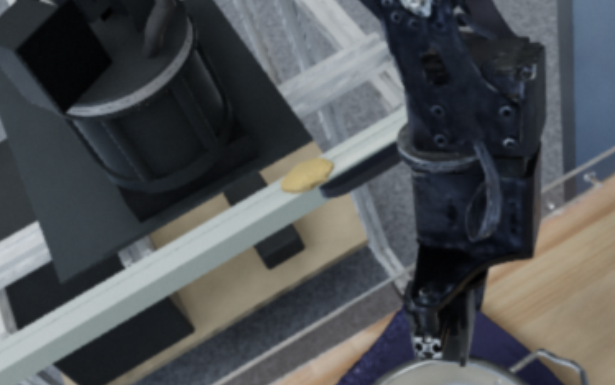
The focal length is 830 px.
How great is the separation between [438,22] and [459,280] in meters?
0.099

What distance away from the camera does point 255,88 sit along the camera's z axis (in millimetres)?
585

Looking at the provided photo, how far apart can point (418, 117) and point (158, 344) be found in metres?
0.846

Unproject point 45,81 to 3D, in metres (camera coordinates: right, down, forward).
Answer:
(-0.134, -0.057, 0.440)

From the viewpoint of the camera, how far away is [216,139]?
51.6 centimetres

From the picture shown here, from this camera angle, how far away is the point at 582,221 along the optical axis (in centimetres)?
45.7

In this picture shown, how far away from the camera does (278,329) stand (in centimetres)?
117.2

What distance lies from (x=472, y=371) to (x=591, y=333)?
77 millimetres

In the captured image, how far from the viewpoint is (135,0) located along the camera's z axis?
472 mm

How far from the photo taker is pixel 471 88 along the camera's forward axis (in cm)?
27.7

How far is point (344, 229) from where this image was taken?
113.4cm

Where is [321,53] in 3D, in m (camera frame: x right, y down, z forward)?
(0.026, -0.244, 1.482)

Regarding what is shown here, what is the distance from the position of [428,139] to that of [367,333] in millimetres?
179

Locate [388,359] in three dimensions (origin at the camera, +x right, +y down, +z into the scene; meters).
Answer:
(0.042, 0.086, 0.427)

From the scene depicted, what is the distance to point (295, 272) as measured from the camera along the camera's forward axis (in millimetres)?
1115

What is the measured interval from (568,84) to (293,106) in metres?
0.213

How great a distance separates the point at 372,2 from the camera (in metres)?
0.278
